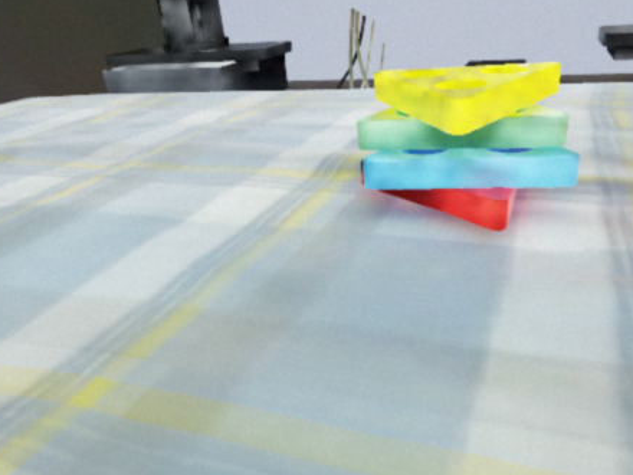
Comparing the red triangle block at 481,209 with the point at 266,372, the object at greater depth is the red triangle block at 481,209.
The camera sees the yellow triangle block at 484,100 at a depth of 11.5cm.
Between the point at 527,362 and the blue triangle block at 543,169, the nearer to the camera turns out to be the point at 527,362.
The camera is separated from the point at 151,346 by 9.5cm.
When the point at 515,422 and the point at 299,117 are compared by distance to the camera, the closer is the point at 515,422.
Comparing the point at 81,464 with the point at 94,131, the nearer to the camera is the point at 81,464.
